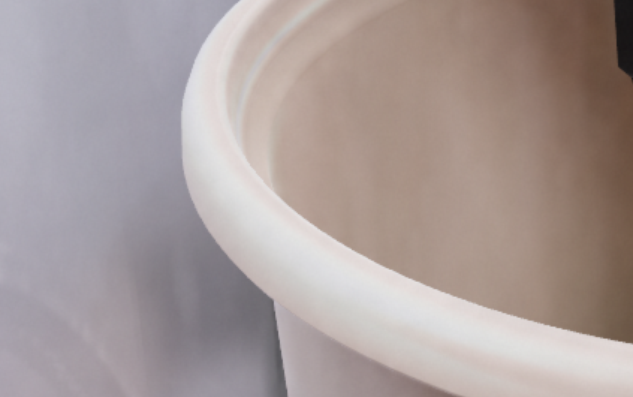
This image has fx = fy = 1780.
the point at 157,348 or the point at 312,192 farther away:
The point at 157,348
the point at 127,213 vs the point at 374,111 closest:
The point at 374,111
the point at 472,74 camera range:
20.3 inches
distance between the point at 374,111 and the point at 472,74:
1.5 inches
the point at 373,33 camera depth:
19.0 inches
